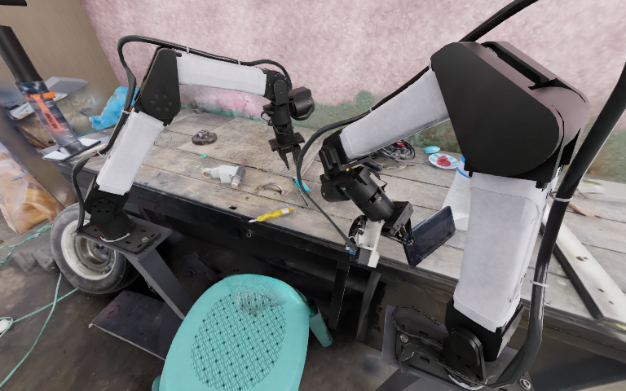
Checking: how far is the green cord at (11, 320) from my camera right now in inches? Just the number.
36.3
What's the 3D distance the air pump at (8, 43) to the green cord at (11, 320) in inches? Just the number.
43.7
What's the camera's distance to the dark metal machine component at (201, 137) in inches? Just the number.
37.5
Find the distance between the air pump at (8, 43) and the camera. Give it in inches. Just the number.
24.6
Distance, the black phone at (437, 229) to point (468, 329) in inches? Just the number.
9.6
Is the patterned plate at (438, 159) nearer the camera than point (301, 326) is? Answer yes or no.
No
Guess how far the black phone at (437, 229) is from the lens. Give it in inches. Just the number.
19.3
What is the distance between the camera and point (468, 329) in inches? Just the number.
11.1
